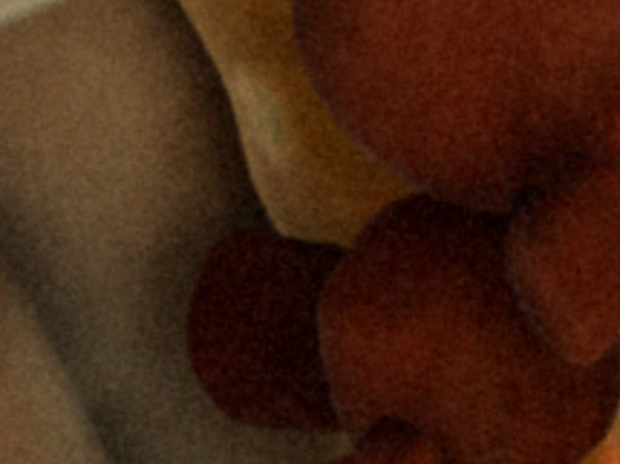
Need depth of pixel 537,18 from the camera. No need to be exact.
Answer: approximately 14 centimeters
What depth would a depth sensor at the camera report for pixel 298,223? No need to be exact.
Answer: approximately 19 centimeters
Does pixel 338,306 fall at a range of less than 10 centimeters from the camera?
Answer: no
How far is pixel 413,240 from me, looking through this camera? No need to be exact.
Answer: approximately 16 centimeters
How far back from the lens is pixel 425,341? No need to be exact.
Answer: approximately 15 centimeters
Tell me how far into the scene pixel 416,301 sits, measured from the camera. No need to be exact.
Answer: approximately 15 centimeters
